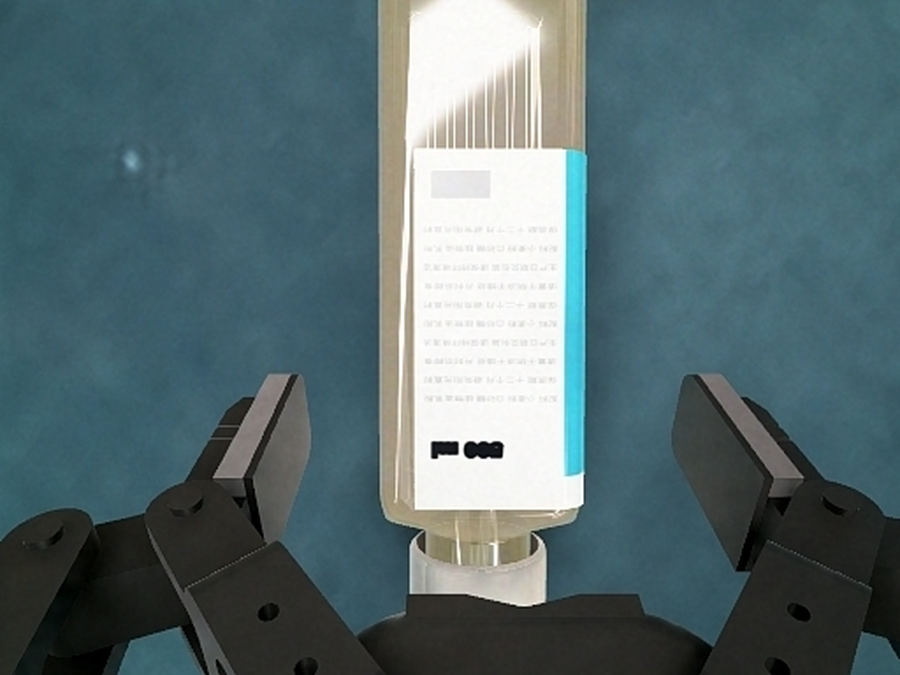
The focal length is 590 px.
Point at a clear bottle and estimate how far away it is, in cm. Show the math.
Position in the image: (491, 183)
Edges: (379, 283), (585, 283)
Size in pixels = 585 - 379 = 206 px
True size ≈ 5.6 cm
Depth = focal length * true size / size in pixels = 590 * 5.6 / 206 = 16.0 cm
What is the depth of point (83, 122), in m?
0.213
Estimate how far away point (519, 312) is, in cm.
16.0
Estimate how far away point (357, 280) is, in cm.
21.5
